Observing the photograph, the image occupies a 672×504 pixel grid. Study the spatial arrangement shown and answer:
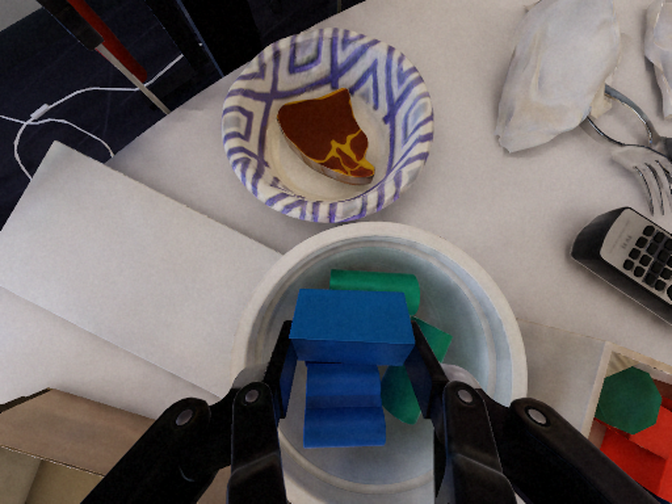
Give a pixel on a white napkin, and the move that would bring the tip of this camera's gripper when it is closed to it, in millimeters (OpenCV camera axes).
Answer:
(545, 43), offset (156, -206, 41)

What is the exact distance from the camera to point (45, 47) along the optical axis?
3.326 ft

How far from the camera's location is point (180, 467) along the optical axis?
0.200 feet

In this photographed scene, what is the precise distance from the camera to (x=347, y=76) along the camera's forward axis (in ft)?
0.567

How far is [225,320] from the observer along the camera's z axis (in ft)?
0.524

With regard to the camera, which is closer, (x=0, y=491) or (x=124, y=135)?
(x=0, y=491)

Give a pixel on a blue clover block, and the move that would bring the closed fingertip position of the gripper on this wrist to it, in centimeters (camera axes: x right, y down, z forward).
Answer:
(331, 399), offset (-1.0, 3.2, -1.4)

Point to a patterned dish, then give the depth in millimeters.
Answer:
(247, 110), 153 millimeters

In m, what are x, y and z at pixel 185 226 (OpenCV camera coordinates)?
(-0.120, -0.020, 0.164)

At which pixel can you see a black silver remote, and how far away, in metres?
(603, 251), 0.152 metres

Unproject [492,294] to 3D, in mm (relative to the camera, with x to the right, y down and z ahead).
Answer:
(85, 23, 112)

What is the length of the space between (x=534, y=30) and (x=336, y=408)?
0.295 metres

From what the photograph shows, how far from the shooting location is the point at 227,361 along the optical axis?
157mm

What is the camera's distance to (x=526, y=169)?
182 mm

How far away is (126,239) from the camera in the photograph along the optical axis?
161mm

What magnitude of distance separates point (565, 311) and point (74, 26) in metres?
0.378

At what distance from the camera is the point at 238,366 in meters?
0.107

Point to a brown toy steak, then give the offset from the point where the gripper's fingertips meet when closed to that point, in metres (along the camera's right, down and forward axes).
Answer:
[314, 127], offset (-0.025, -0.143, 0.046)

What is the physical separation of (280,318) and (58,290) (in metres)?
0.177

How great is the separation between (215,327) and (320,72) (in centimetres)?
22.3

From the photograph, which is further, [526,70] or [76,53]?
[76,53]

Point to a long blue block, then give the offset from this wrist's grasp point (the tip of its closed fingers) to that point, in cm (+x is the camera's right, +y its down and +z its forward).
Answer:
(343, 340), offset (-0.4, -0.3, -2.4)

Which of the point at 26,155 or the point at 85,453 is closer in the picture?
the point at 85,453
